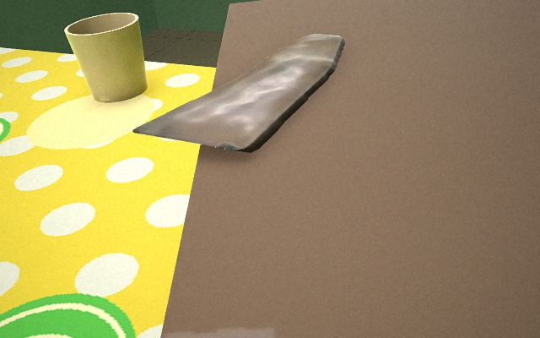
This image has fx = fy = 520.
Please compare point (213,233) and the beige cup at (105,69) and say which is nearer to the camera.
Point (213,233), by the look of it.
Next, the distance between point (129,36) and point (184,273). Report lengths in centimetres.
Best guess: 27.9 centimetres.
Depth-wise, which is further back, point (184,273) or point (129,36)?
Point (129,36) sits farther back.
is point (175,293) behind point (206,160) depth-wise
no
Need the farther of point (243,90) and point (390,292) from the camera.
Point (243,90) lies farther out.
How distant is point (243,90) from the beige cup at (105,69) in centimetres?
Best guess: 21.9 centimetres.
Estimate, in the real 3D scene, the distance from point (213,233) to point (206,160). Report lengths in centimetres.
approx 3.1 centimetres
